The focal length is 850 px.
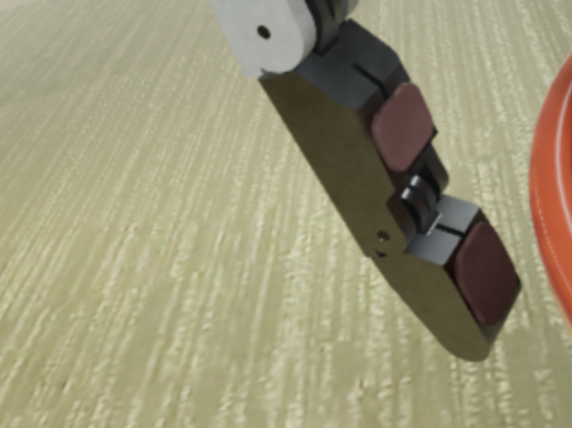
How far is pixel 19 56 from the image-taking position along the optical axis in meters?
1.525

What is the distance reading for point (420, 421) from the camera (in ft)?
1.830

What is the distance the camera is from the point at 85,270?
0.856 meters

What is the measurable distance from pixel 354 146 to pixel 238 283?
1.606 ft

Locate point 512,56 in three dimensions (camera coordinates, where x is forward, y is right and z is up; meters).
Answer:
(0.908, 0.249, 0.173)

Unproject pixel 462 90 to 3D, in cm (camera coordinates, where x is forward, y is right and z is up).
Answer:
(88.3, 18.7, 13.0)

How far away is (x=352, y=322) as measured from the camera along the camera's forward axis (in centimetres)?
65.7

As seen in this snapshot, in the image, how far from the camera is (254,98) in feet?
3.438

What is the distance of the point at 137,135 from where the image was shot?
107.7cm

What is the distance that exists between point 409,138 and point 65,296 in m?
0.613

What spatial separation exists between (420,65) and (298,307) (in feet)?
1.293

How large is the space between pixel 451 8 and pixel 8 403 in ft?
2.253

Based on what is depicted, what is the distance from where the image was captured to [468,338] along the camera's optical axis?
304 mm

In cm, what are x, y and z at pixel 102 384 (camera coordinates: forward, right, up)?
(70.7, -14.1, -13.1)

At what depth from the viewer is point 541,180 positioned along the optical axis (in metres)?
0.195

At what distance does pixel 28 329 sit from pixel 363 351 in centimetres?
33.6

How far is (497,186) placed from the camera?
2.385 feet

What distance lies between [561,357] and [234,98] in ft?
2.023
